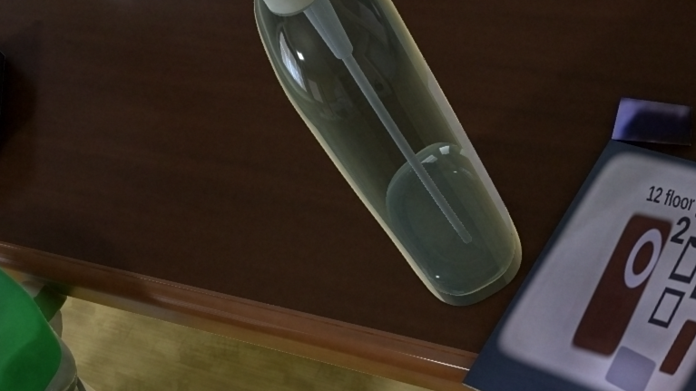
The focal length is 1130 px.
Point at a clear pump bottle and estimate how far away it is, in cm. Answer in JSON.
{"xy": [338, 79], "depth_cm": 47.8}
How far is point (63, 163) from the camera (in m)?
0.808
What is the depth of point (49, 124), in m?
0.834
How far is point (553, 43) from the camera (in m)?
0.695
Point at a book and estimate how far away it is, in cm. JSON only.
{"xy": [673, 276], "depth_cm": 58.6}
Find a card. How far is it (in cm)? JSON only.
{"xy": [661, 124], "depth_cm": 63.5}
